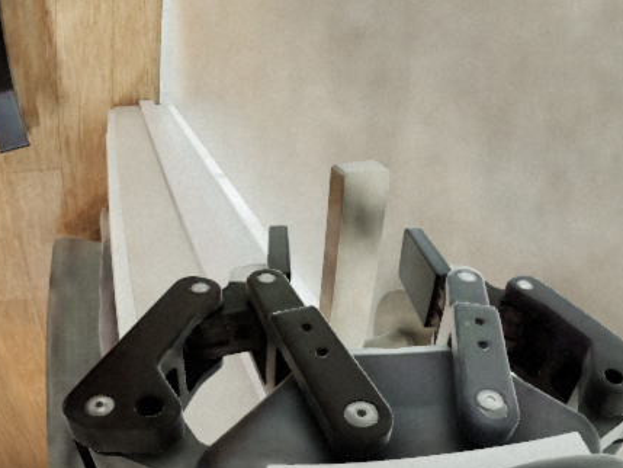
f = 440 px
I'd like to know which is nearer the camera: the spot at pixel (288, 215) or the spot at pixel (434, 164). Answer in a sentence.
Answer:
The spot at pixel (434, 164) is closer.
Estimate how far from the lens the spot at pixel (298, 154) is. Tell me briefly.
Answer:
14.0 inches, roughly.
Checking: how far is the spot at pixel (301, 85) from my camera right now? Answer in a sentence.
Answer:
Its depth is about 13.0 inches.
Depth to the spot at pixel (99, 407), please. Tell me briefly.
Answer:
2.8 inches or so.
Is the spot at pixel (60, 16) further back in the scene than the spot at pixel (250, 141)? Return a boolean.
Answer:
True
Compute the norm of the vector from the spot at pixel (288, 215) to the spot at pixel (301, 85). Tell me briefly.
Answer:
About 4.8 inches apart.
